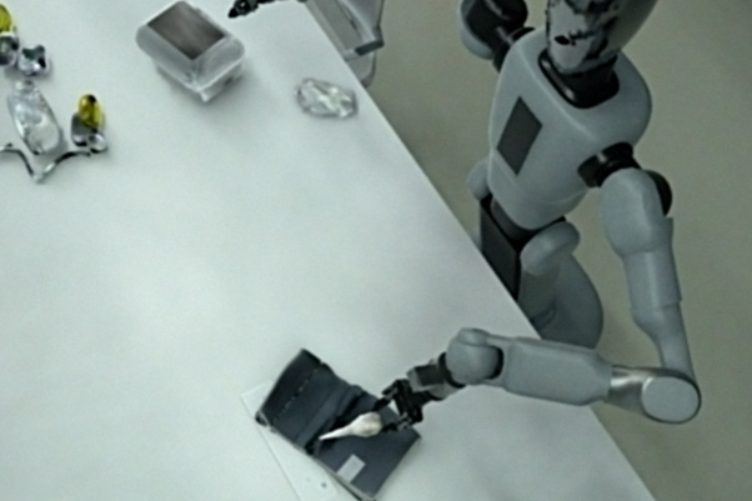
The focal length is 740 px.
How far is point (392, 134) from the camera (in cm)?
188.7
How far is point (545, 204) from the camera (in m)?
1.450
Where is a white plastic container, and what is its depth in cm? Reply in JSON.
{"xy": [183, 53], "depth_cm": 172.7}
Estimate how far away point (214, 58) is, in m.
1.752
